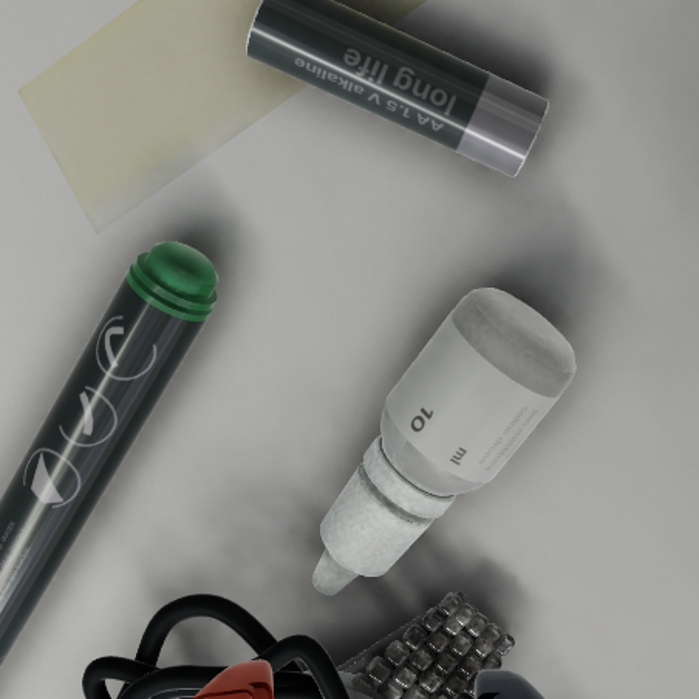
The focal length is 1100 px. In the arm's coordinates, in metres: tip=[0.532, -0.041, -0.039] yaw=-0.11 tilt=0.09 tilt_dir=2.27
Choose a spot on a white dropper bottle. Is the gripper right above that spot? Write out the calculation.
White dropper bottle: at (477, 419)
Spot straight below the gripper: (397, 503)
Offset right in the picture: about 0.014 m
Offset up in the picture: about 0.018 m
Picture right, in the arm's axes = (cos(yaw), sin(yaw)) = (cos(-0.11), sin(-0.11)) = (0.994, -0.110)
Picture up, in the arm's axes = (-sin(yaw), cos(yaw)) = (0.110, 0.994)
Move = offset right * picture right + offset up * picture up = 0.014 * (0.994, -0.110) + 0.018 * (0.110, 0.994) = (0.016, 0.016) m
Target = tip + move = (0.532, -0.041) + (0.016, 0.016) = (0.548, -0.025) m
Length of the move = sqrt(0.016^2 + 0.016^2) = 0.023 m
Lined up (within 0.02 m)? 0.023 >= 0.02, so no
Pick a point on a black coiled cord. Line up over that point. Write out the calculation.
Black coiled cord: at (143, 673)
Spot straight below the gripper: (397, 503)
Offset right in the picture: about -0.047 m
Offset up in the picture: about -0.034 m
Picture right, in the arm's axes = (cos(yaw), sin(yaw)) = (cos(-0.11), sin(-0.11)) = (0.994, -0.110)
Picture up, in the arm's axes = (-sin(yaw), cos(yaw)) = (0.110, 0.994)
Move = offset right * picture right + offset up * picture up = -0.047 * (0.994, -0.110) + (-0.034) * (0.110, 0.994) = (-0.050, -0.029) m
Target = tip + move = (0.532, -0.041) + (-0.050, -0.029) = (0.482, -0.070) m
Length of the move = sqrt((-0.050)^2 + (-0.029)^2) = 0.058 m
Lined up already (within 0.02 m)? 0.058 >= 0.02, so no
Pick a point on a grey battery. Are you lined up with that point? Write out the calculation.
Grey battery: at (296, 40)
Spot straight below the gripper: (397, 503)
Offset right in the picture: about -0.015 m
Offset up in the picture: about 0.077 m
Picture right, in the arm's axes = (cos(yaw), sin(yaw)) = (cos(-0.11), sin(-0.11)) = (0.994, -0.110)
Picture up, in the arm's axes = (-sin(yaw), cos(yaw)) = (0.110, 0.994)
Move = offset right * picture right + offset up * picture up = -0.015 * (0.994, -0.110) + 0.077 * (0.110, 0.994) = (-0.006, 0.078) m
Target = tip + move = (0.532, -0.041) + (-0.006, 0.078) = (0.526, 0.037) m
Length of the move = sqrt((-0.006)^2 + 0.078^2) = 0.078 m
Lined up (within 0.02 m)? 0.078 >= 0.02, so no
